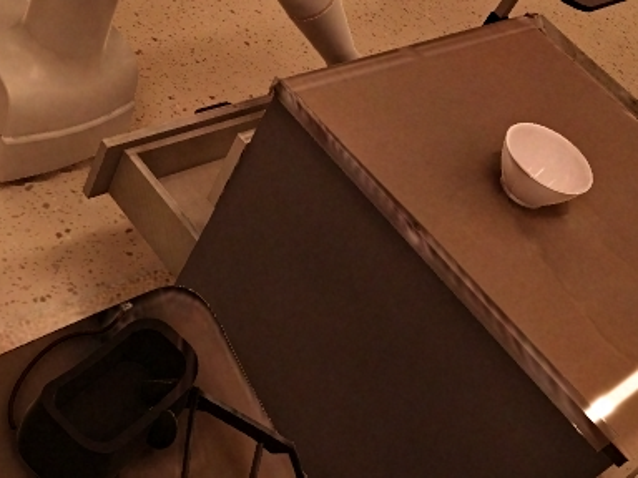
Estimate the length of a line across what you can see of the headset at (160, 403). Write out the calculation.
Physical size ≈ 12.5 cm
Endpoints: (160, 320), (160, 449)
Size in the image = 449 - 320 = 129 px
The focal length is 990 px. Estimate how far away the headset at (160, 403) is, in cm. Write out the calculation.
Distance = focal length · physical size / size in the image = 990 · 12.5 / 129 = 95.9 cm
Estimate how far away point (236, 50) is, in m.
2.863
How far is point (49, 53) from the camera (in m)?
2.045
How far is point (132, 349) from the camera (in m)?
0.988
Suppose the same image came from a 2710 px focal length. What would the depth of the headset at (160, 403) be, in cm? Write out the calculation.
Distance = focal length · physical size / size in the image = 2710 · 12.5 / 129 = 262.6 cm
